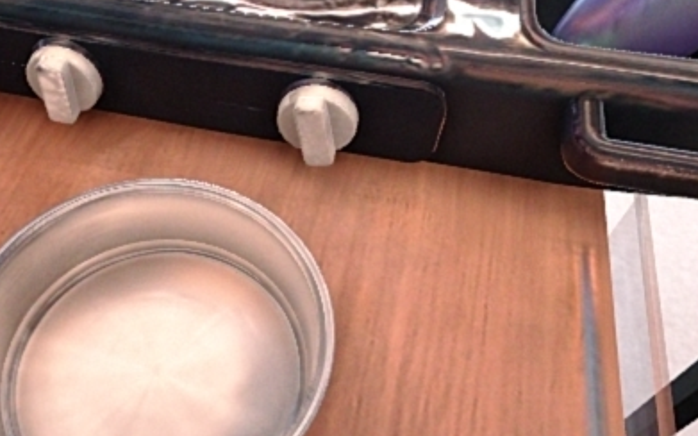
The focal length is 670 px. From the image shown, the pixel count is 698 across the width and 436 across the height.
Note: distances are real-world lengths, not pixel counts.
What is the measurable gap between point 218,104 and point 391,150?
0.06 metres

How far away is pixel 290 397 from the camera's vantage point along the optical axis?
7.33 inches

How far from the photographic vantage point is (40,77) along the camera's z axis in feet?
0.70

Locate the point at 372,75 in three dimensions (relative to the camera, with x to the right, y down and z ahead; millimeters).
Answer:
(6, -45, 218)

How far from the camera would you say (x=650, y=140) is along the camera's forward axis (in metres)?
0.23

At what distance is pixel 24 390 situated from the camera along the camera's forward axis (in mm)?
177

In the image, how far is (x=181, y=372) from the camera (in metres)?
0.19

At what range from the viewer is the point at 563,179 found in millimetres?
244

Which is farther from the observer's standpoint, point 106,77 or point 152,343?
point 106,77

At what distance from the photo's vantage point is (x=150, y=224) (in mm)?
202

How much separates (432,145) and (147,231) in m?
0.10

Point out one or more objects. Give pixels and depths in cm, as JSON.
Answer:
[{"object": "saucepan", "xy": [124, 411], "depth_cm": 17.8}]

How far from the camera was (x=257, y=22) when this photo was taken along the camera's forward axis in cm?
21.7

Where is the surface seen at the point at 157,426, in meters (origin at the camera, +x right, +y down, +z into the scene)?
(-0.053, 0.057, 0.177)

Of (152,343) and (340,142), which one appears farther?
(340,142)

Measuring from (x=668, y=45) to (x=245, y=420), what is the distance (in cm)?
18.0

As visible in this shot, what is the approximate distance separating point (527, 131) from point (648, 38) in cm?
4.8
